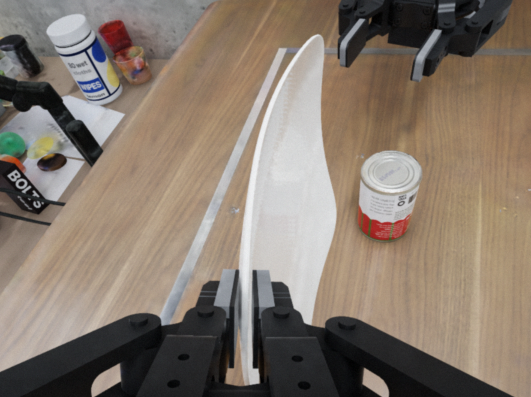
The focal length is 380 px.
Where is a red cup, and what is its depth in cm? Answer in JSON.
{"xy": [113, 30], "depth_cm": 113.6}
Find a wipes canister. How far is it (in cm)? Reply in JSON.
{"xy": [80, 47], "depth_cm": 98.1}
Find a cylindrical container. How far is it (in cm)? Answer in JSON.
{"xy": [29, 58], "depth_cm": 124.8}
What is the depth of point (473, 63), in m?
0.68
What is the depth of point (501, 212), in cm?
49.8
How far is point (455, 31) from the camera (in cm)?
29.2
